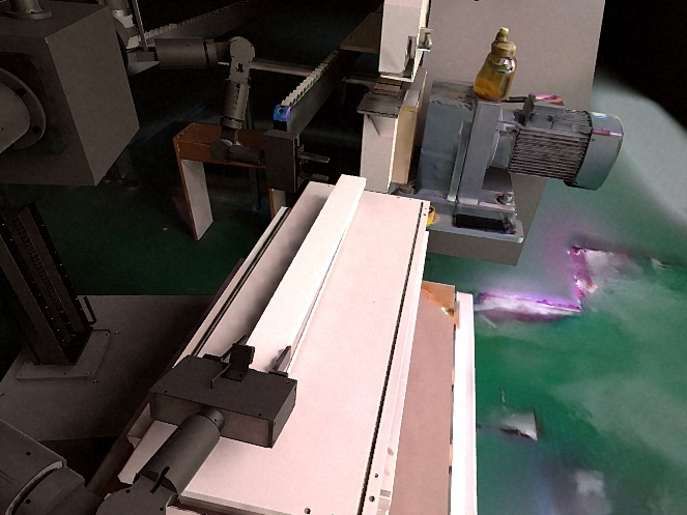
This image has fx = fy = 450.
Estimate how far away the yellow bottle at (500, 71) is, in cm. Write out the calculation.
True size ≈ 10.5 cm
Opposite edges: (481, 66), (513, 75)
Size in pixels = √((513 - 481)² + (75 - 66)²) = 33 px
Distance = focal length · true size / size in pixels = 450 · 10.5 / 33 = 143.2 cm
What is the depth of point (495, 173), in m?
1.846
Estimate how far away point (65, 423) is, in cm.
114.3
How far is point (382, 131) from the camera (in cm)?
146.9
